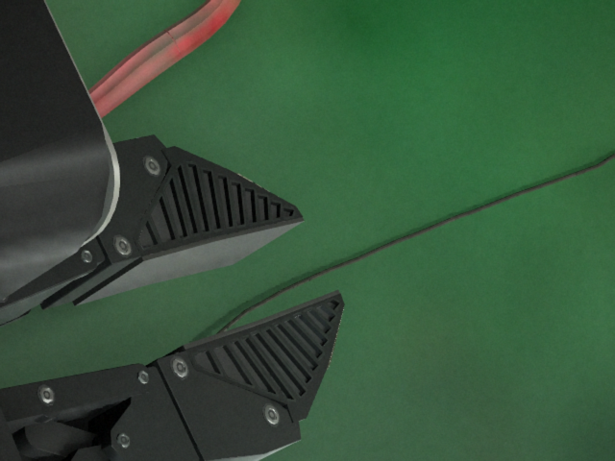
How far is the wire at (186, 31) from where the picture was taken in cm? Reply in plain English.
I'd say 39.9 cm.
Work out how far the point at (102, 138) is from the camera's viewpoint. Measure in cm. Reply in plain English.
Approximately 12.0 cm.
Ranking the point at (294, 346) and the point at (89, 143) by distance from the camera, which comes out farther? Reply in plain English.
The point at (294, 346) is further away.
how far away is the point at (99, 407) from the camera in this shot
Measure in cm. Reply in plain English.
About 26.3 cm from the camera.
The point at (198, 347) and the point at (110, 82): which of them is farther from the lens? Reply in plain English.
The point at (110, 82) is deeper.
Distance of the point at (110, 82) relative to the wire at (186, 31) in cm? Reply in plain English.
I'd say 2.9 cm.
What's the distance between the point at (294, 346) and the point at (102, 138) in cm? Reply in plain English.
Roughly 19.8 cm in a straight line.
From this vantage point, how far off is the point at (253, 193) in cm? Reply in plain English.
The depth is 32.8 cm.
